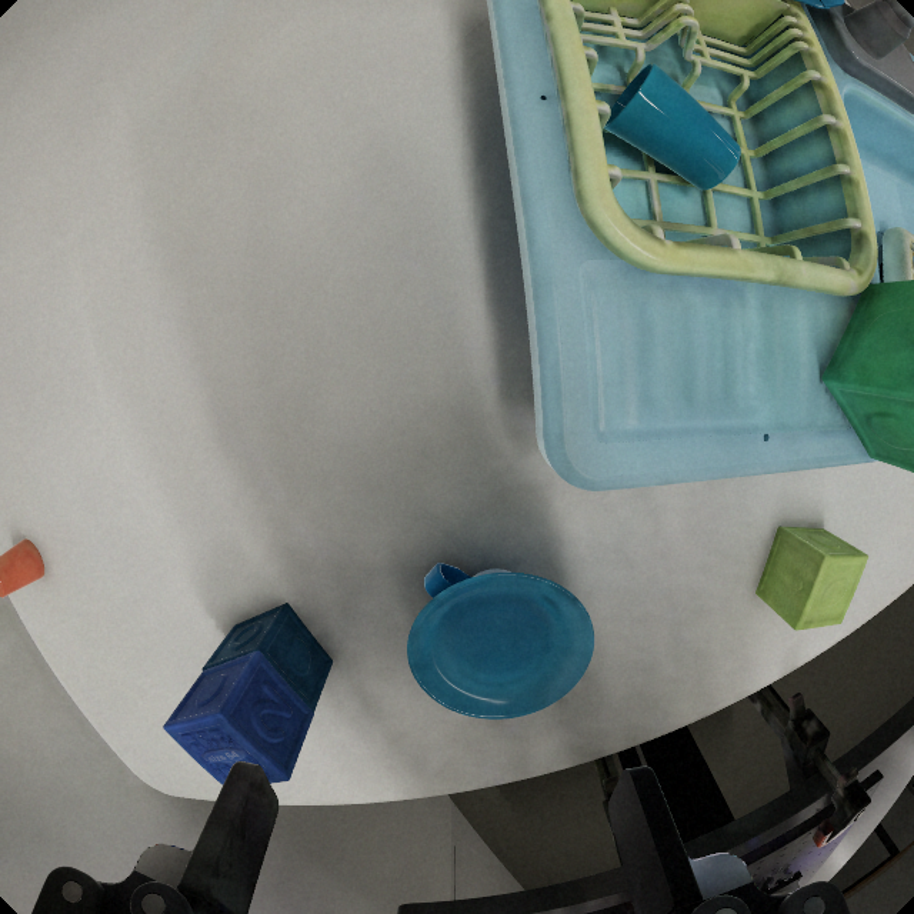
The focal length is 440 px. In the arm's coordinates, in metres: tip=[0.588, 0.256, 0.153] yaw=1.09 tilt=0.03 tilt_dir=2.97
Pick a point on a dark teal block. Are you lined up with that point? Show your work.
Dark teal block: pixel (266, 634)
Where the gripper would land: (452, 526)
Gap right in the picture ≈ -0.109 m
Gap up in the picture ≈ -0.057 m
Picture right, in the arm's axes = (cos(yaw), sin(yaw)) = (cos(1.09), sin(1.09)) = (0.462, 0.887)
Picture up, in the arm's axes = (-sin(yaw), cos(yaw)) = (-0.887, 0.462)
Move = gap right · picture right + gap up · picture up = -0.109 · (0.462, 0.887) + (-0.057) · (-0.887, 0.462) = (0.000, -0.123) m
Goal = tip + move = (0.588, 0.256) + (0.000, -0.123) = (0.588, 0.133) m
Distance to move = √(0.000² + (-0.123)²) = 0.123 m
Lined up (within 0.02 m)? 0.123 ≥ 0.02, so no
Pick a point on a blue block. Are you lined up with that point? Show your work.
Blue block: pixel (263, 711)
Where the gripper would land: (452, 526)
Gap right in the picture ≈ -0.097 m
Gap up in the picture ≈ -0.074 m
Picture right, in the arm's axes = (cos(yaw), sin(yaw)) = (cos(1.09), sin(1.09)) = (0.462, 0.887)
Picture up, in the arm's axes = (-sin(yaw), cos(yaw)) = (-0.887, 0.462)
Move = gap right · picture right + gap up · picture up = -0.097 · (0.462, 0.887) + (-0.074) · (-0.887, 0.462) = (0.021, -0.120) m
Goal = tip + move = (0.588, 0.256) + (0.021, -0.120) = (0.609, 0.136) m
Distance to move = √(0.021² + (-0.120)²) = 0.122 m
Lined up (within 0.02 m)? 0.122 ≥ 0.02, so no
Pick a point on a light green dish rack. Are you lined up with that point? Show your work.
Light green dish rack: pixel (651, 246)
Where the gripper would land: (452, 526)
Gap right in the picture ≈ 0.062 m
Gap up in the picture ≈ 0.132 m
Picture right, in the arm's axes = (cos(yaw), sin(yaw)) = (cos(1.09), sin(1.09)) = (0.462, 0.887)
Picture up, in the arm's axes = (-sin(yaw), cos(yaw)) = (-0.887, 0.462)
Move = gap right · picture right + gap up · picture up = 0.062 · (0.462, 0.887) + 0.132 · (-0.887, 0.462) = (-0.088, 0.116) m
Goal = tip + move = (0.588, 0.256) + (-0.088, 0.116) = (0.500, 0.372) m
Distance to move = √((-0.088)² + 0.116²) = 0.146 m
Lined up (within 0.02 m)? 0.146 ≥ 0.02, so no
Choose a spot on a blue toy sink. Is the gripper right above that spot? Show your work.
Blue toy sink: pixel (743, 397)
Where the gripper would land: (452, 526)
Gap right in the picture ≈ 0.104 m
Gap up in the picture ≈ 0.086 m
Picture right, in the arm's axes = (cos(yaw), sin(yaw)) = (cos(1.09), sin(1.09)) = (0.462, 0.887)
Picture up, in the arm's axes = (-sin(yaw), cos(yaw)) = (-0.887, 0.462)
Move = gap right · picture right + gap up · picture up = 0.104 · (0.462, 0.887) + 0.086 · (-0.887, 0.462) = (-0.028, 0.132) m
Goal = tip + move = (0.588, 0.256) + (-0.028, 0.132) = (0.560, 0.388) m
Distance to move = √((-0.028)² + 0.132²) = 0.135 m
Lined up (within 0.02 m)? 0.135 ≥ 0.02, so no
